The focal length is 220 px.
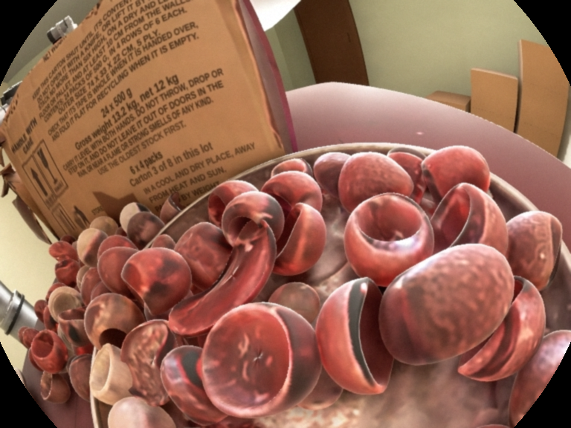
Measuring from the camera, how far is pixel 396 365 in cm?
6.1

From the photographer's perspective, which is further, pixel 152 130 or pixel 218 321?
pixel 152 130

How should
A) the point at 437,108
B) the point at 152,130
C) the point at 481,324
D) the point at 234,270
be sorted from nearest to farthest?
1. the point at 481,324
2. the point at 234,270
3. the point at 152,130
4. the point at 437,108

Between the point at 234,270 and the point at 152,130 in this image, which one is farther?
the point at 152,130

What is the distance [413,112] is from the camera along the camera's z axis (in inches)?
9.82

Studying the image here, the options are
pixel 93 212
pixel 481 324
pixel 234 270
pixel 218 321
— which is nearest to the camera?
pixel 481 324

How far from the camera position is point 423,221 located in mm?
71

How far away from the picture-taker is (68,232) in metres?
0.18

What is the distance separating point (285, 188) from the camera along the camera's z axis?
0.372 ft

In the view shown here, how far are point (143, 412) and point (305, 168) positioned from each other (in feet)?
0.55

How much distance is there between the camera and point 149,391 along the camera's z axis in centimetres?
5.9

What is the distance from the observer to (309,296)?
0.09m

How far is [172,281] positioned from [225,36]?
169mm

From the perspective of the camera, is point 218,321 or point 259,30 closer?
point 218,321

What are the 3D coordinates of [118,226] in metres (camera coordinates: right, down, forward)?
(-0.182, 0.013, 0.186)

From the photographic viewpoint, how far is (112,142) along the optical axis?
14.0 centimetres

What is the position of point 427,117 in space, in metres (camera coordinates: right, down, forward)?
(0.193, -0.132, 0.228)

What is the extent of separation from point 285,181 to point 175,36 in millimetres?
144

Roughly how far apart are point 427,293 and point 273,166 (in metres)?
0.15

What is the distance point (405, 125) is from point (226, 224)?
239mm

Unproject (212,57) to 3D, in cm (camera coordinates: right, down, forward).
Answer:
(-5.6, -11.9, 12.7)

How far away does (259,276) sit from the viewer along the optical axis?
0.08 m

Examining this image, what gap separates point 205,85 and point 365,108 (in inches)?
10.33
